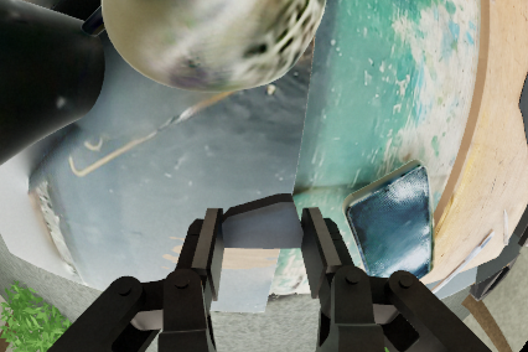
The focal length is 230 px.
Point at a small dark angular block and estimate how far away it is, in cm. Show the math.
Pixel: (277, 227)
Opposite edges: (221, 221), (299, 221)
Size in pixels = 299 - 221 = 78 px
Real size ~ 3.4 cm
Distance from the camera = focal length * real size / size in pixels = 230 * 3.4 / 78 = 10.0 cm
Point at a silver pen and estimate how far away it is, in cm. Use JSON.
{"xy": [481, 244], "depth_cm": 18.7}
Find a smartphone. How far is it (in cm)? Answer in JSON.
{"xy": [386, 215], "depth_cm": 15.0}
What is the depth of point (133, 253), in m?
0.159
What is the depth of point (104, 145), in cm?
12.7
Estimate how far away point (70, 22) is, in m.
0.076
